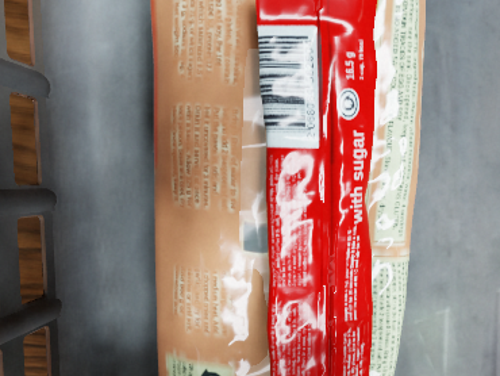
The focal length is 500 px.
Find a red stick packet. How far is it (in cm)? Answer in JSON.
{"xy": [326, 168], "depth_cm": 13.7}
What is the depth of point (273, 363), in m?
0.142
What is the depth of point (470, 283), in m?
0.185
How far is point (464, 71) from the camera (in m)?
0.176
